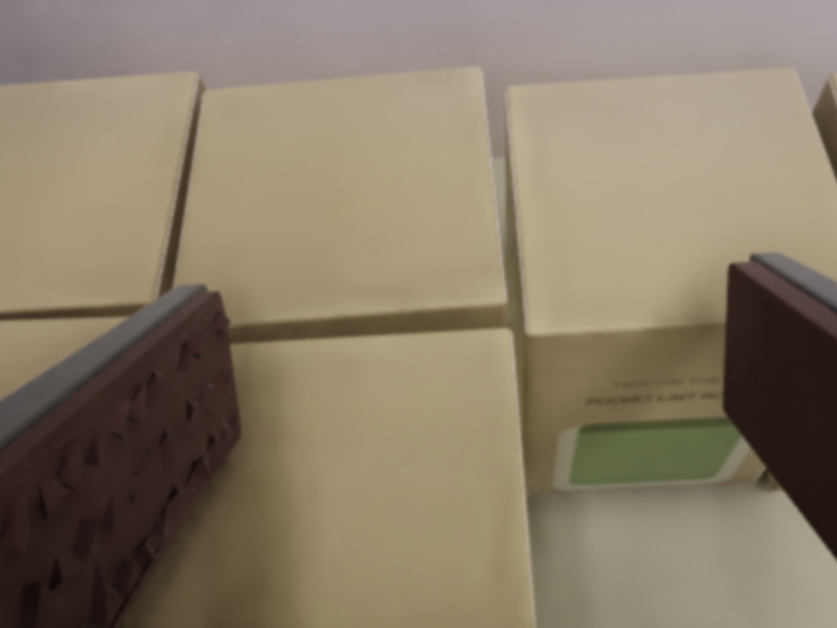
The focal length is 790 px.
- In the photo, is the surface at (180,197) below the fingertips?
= no
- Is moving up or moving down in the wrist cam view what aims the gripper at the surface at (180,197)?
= up
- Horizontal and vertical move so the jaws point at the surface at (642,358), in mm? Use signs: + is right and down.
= [24, 7]
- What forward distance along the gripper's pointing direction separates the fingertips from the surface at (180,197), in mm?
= 34
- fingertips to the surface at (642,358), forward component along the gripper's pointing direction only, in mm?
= 17
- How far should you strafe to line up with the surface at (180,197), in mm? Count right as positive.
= -48
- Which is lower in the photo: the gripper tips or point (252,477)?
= point (252,477)
